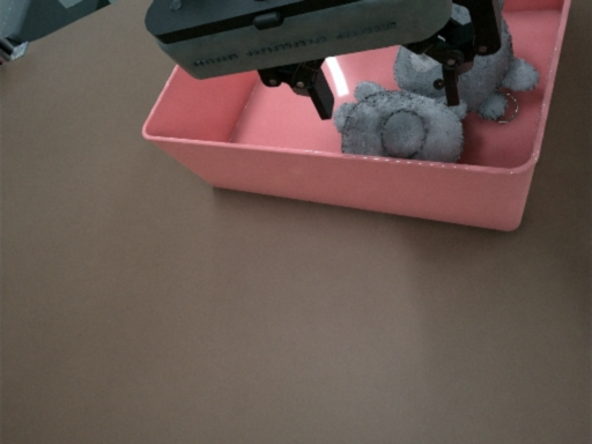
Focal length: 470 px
From the surface at <195, 288>, how far is the surface at <582, 101>? Answer in a sentence. Answer: Between the surface at <195, 288> and the surface at <582, 101>, the distance is 37.2 centimeters.
Who's closer to the camera, the surface at <582, 101> or the surface at <128, 303>? Answer in a sentence. Answer: Of the two, the surface at <582, 101> and the surface at <128, 303>, the one nearest the camera is the surface at <582, 101>.
How far apart are the surface at <128, 303> and the surface at <269, 127> in real space, point to point? Answer in a sentence. Answer: Measured in 3D, the distance from the surface at <128, 303> to the surface at <269, 127> is 23.3 centimeters.
